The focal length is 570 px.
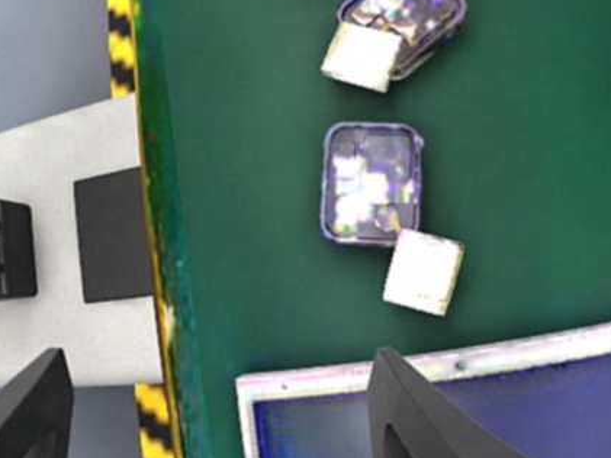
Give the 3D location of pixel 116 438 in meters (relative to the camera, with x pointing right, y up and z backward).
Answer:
(-0.365, -0.418, -1.027)

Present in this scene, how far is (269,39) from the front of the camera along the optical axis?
245 mm

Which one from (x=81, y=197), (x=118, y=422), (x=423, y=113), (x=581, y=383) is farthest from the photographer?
(x=118, y=422)

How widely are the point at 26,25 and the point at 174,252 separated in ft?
3.875

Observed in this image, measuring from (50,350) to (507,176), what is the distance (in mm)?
185

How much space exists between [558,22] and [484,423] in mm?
170

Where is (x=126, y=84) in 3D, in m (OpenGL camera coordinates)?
(-0.355, 0.294, -1.081)

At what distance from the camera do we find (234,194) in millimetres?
243

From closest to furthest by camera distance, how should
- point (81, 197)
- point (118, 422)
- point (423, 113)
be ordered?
point (423, 113), point (81, 197), point (118, 422)

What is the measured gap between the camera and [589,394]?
0.657 feet

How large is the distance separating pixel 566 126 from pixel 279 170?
0.406ft

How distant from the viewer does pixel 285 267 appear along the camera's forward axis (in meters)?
0.236

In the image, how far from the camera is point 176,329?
0.242 meters

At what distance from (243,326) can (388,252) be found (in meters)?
0.068

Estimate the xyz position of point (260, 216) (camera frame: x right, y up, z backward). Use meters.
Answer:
(-0.019, 0.005, -0.240)

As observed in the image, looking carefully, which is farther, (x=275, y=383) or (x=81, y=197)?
(x=81, y=197)

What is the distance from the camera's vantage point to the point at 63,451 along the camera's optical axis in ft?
0.316

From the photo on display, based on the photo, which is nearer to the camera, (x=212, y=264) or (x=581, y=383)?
(x=581, y=383)

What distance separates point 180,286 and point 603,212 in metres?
0.183

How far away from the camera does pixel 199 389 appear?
23.8 centimetres

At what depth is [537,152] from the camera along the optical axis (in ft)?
0.722

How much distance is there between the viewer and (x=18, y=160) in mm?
888
